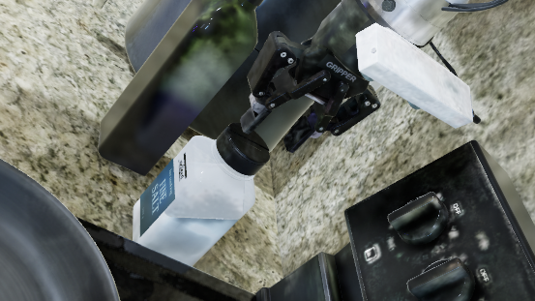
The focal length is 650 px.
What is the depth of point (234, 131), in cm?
65.7
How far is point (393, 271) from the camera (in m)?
0.548
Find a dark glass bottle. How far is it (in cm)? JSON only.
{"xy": [218, 28], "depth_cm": 66.6}
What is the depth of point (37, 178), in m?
0.669
